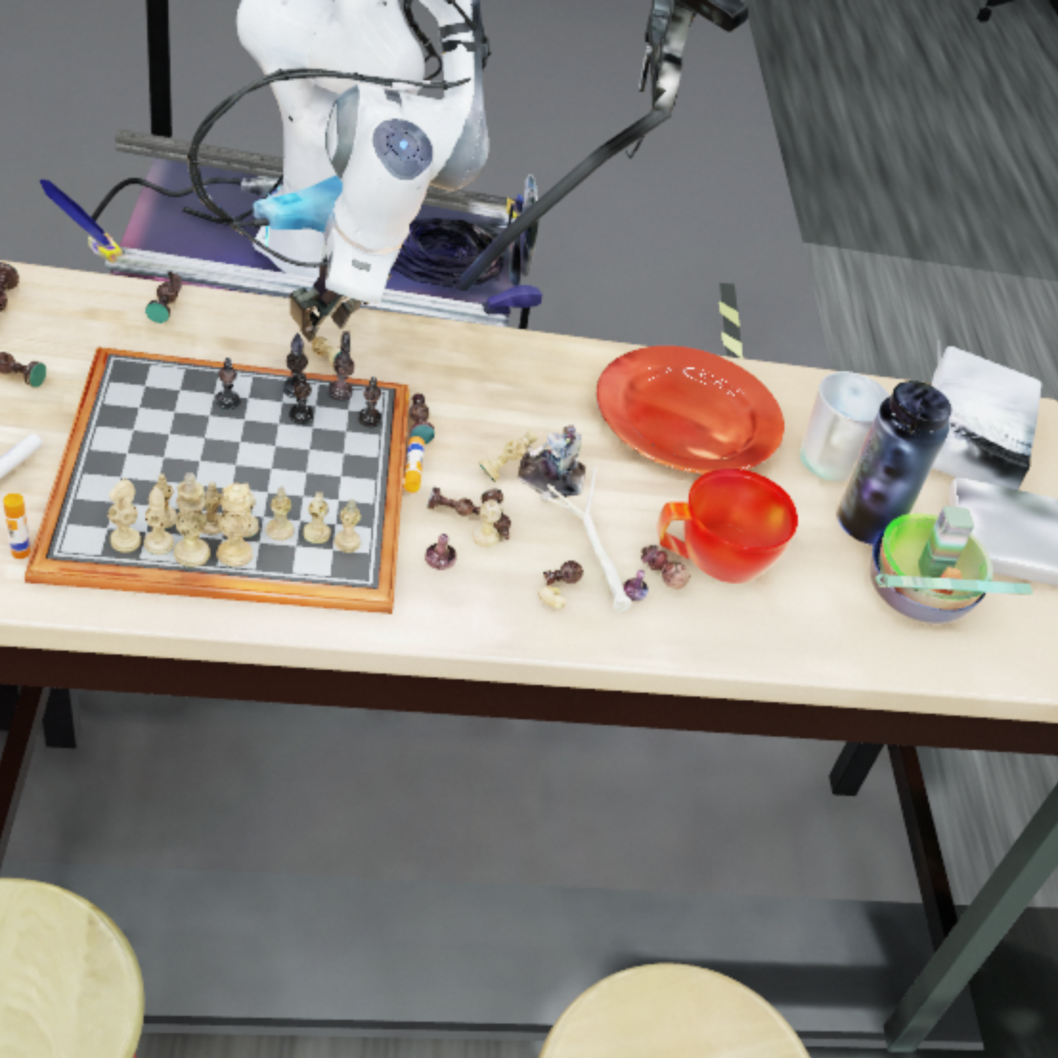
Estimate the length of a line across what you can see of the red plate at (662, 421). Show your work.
Physical size ≈ 25.8 cm
Edges: (598, 379), (782, 440)
Apparent size = √((782 - 598)² + (440 - 379)²) = 194 px
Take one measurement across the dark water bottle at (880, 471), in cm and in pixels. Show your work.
Physical size ≈ 8.8 cm
Edges: (857, 461), (921, 489)
Apparent size = √((921 - 857)² + (489 - 461)²) = 70 px
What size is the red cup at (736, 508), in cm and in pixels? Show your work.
Physical size ≈ 14.2 cm
Edges: (699, 568), (758, 474)
Apparent size = √((758 - 699)² + (568 - 474)²) = 111 px
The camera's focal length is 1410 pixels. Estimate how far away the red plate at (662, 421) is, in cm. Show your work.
Distance from the camera = focal length · physical size / apparent size = 1410 · 25.8 / 194 = 187.5 cm
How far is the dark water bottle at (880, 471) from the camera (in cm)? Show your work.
Distance from the camera = focal length · physical size / apparent size = 1410 · 8.8 / 70 = 177.3 cm
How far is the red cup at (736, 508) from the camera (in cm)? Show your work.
Distance from the camera = focal length · physical size / apparent size = 1410 · 14.2 / 111 = 180.4 cm
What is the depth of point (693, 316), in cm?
368.9
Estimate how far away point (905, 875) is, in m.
2.684
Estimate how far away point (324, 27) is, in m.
1.796
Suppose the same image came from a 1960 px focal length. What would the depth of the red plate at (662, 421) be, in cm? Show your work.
Distance from the camera = focal length · physical size / apparent size = 1960 · 25.8 / 194 = 260.7 cm
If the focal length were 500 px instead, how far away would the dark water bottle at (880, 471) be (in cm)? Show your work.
Distance from the camera = focal length · physical size / apparent size = 500 · 8.8 / 70 = 62.9 cm
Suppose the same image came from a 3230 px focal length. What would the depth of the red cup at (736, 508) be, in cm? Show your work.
Distance from the camera = focal length · physical size / apparent size = 3230 · 14.2 / 111 = 413.2 cm
